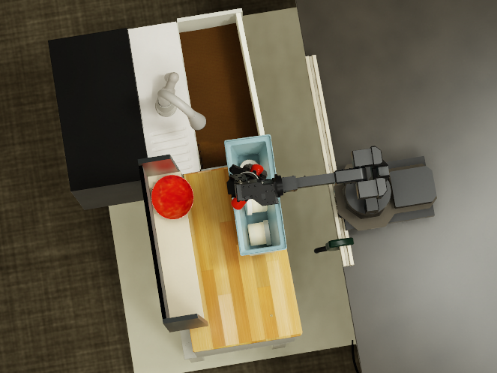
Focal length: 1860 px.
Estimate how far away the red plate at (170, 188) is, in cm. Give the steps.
Physical size ≈ 9.9 cm
Edge pixels: (172, 174), (172, 219)
Apparent size = 219 - 174 = 45 px
Distance = focal length · physical size / apparent size = 1860 · 9.9 / 45 = 409.2 cm
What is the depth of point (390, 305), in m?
4.242
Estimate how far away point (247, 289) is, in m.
4.206
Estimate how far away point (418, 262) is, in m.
4.256
